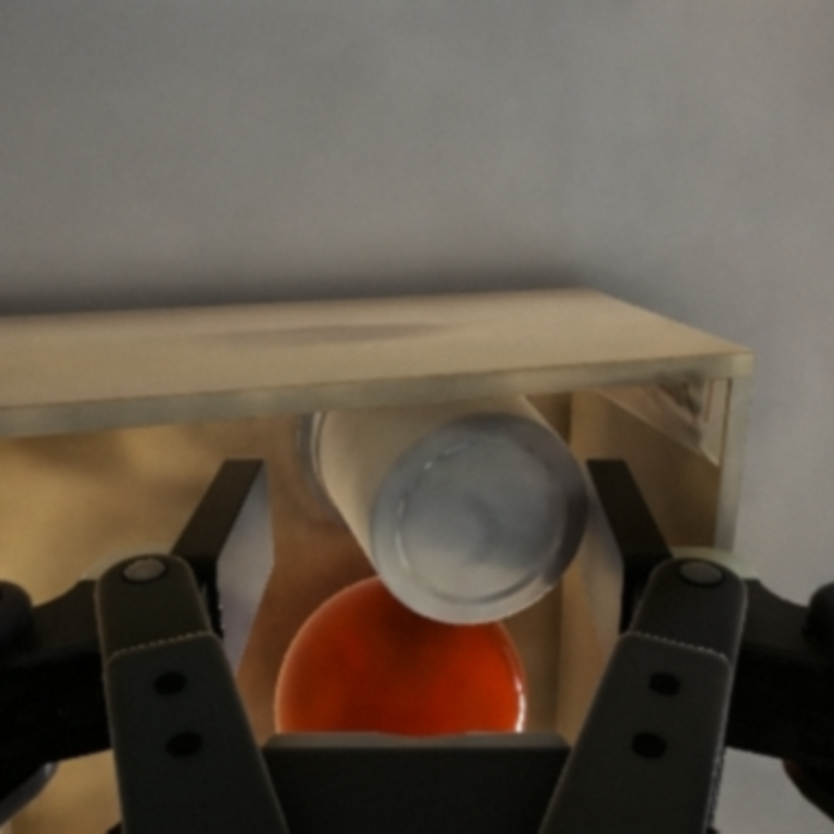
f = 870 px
In the eye-in-hand camera, the up/down gap between the gripper's aim and the surface at (24, 168) is fifty-eight millimetres up.
To grasp the surface at (550, 5), the jaws have to slide right.
Distance from the claw tips to the surface at (739, 79) is estimated at one hundred ten millimetres.
The arm's lateral step to align the jaws with the surface at (24, 168) is seventy-one millimetres left.
